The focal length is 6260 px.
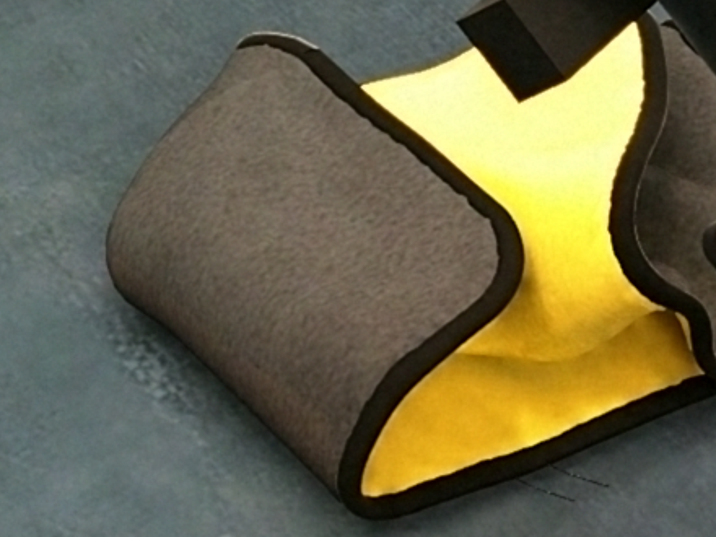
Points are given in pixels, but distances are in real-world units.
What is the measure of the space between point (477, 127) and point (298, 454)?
0.400 ft

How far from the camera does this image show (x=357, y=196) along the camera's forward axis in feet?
5.590

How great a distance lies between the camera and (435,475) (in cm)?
169.5

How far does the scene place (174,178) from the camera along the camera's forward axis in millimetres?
1720

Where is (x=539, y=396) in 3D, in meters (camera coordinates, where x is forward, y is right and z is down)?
(1.714, 0.050, 0.035)

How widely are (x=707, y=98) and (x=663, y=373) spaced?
9.2cm

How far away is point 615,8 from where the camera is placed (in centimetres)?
148.4

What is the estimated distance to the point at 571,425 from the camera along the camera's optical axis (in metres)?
1.708

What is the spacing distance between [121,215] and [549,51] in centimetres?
27.5

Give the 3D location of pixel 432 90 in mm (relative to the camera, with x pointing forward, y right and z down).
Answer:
(1762, 21, -50)

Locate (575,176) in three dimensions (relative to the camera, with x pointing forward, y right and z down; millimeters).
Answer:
(1689, 59, -25)

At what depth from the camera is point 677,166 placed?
5.774 feet

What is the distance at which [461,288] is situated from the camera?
5.485ft

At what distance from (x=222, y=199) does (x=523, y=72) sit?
0.236 meters

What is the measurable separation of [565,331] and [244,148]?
105 millimetres

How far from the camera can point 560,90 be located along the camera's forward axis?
174.6 centimetres

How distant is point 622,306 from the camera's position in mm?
1673

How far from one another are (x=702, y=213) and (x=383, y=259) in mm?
101
